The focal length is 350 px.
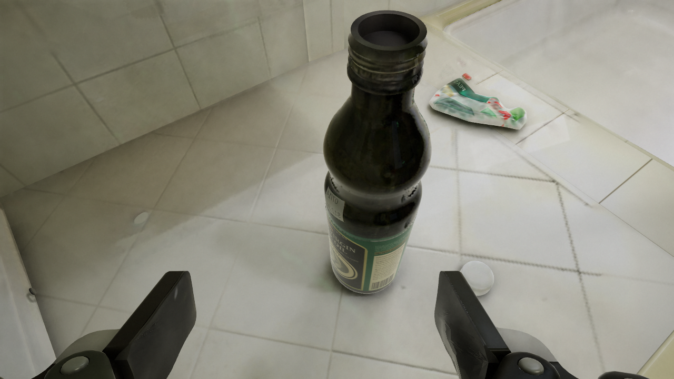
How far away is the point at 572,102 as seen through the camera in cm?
73.7

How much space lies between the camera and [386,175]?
18.2 cm

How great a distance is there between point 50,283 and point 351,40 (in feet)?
1.216

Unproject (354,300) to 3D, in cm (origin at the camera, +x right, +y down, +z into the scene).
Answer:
(1.6, 10.1, 32.0)

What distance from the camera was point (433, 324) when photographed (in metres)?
0.306

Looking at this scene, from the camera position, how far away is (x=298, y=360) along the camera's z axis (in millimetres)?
292

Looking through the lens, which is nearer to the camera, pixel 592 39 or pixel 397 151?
pixel 397 151

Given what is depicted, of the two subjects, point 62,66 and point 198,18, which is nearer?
point 62,66

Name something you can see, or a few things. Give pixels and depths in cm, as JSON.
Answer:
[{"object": "dark glass bottle", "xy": [384, 115], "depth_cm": 16.7}, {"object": "crumpled wrapper", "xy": [454, 95], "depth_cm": 46.1}]

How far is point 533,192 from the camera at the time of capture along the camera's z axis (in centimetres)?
38.8

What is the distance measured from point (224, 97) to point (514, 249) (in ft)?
1.343

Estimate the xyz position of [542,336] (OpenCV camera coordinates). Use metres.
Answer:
(0.175, 0.125, 0.299)

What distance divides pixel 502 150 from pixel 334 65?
271 mm

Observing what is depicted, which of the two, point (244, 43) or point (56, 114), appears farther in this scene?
point (244, 43)

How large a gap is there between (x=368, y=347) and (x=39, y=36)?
412 millimetres

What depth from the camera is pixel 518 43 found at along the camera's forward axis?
2.478 feet

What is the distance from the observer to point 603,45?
33.35 inches

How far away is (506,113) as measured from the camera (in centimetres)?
43.4
